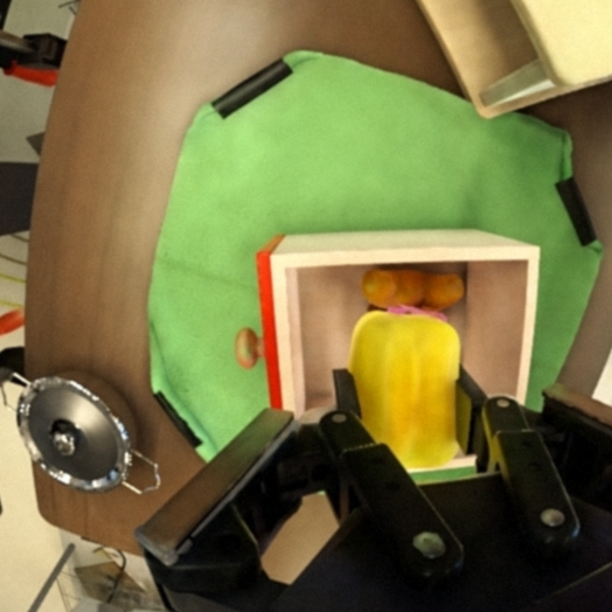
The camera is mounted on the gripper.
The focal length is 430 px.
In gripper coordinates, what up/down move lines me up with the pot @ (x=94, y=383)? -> down by 5.1 cm
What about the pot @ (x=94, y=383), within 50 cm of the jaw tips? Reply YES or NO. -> YES
